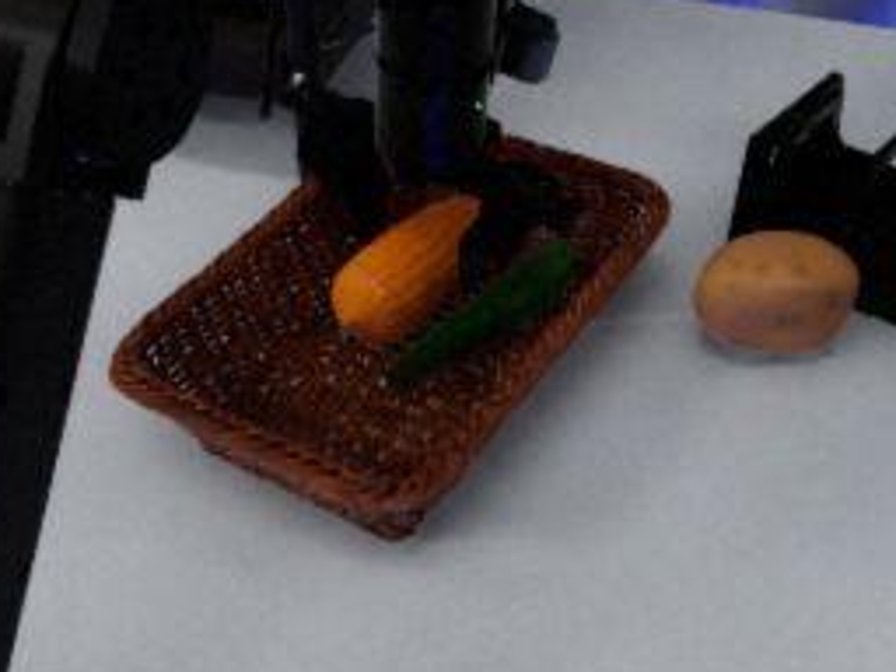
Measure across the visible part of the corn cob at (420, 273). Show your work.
Actual size ≈ 4.9 cm
Opposite edges: (381, 234), (444, 297)
Size in pixels = √((444 − 381)² + (297 − 234)²) = 89 px
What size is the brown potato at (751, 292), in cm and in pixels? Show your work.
Actual size ≈ 8.8 cm
Opposite edges: (693, 292), (857, 292)
Size in pixels = 857 − 693 = 164 px
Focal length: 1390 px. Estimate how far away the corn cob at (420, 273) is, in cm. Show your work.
Distance = focal length × actual size ÷ size in pixels = 1390 × 4.9 ÷ 89 = 76.5 cm
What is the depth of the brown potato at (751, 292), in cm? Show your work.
Distance = focal length × actual size ÷ size in pixels = 1390 × 8.8 ÷ 164 = 74.6 cm
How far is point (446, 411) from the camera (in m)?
0.72
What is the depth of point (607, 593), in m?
0.64
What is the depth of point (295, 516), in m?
0.69
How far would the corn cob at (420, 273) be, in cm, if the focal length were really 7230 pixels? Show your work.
Distance = focal length × actual size ÷ size in pixels = 7230 × 4.9 ÷ 89 = 398.1 cm
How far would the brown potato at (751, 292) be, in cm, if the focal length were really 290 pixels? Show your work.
Distance = focal length × actual size ÷ size in pixels = 290 × 8.8 ÷ 164 = 15.6 cm
